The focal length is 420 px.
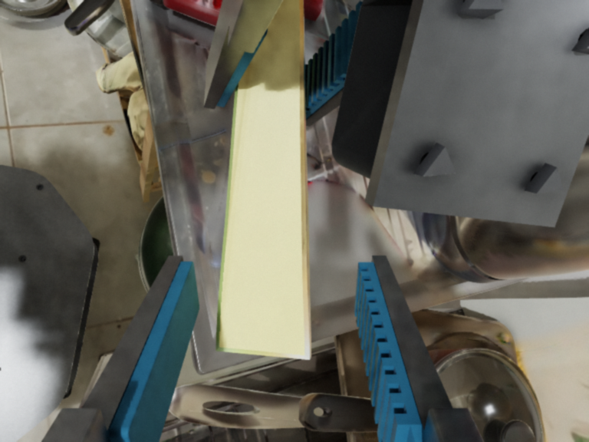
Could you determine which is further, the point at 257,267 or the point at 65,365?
the point at 65,365

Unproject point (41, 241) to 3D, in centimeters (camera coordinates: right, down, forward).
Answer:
(-47.8, 3.8, 80.0)

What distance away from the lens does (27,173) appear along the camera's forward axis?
0.814 metres

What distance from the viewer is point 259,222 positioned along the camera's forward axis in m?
0.119

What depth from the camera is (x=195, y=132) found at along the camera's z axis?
1.448 ft

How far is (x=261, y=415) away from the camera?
403mm

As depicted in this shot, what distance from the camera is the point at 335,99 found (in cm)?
13.0

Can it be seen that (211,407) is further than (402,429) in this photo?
Yes

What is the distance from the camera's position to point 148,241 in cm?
92.7

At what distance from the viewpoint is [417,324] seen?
1.791 ft

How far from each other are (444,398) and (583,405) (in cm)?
56.0

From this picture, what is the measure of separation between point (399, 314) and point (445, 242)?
17.11 inches

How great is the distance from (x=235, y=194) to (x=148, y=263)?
857 mm

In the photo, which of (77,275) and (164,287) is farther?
(77,275)

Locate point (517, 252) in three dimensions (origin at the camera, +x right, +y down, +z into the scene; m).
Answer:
(0.221, 0.031, 0.421)

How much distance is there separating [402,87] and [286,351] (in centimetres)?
8.4

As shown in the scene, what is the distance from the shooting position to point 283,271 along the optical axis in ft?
0.381

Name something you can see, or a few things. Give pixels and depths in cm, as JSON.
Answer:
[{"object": "saucepan", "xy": [338, 410], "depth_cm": 38.7}]
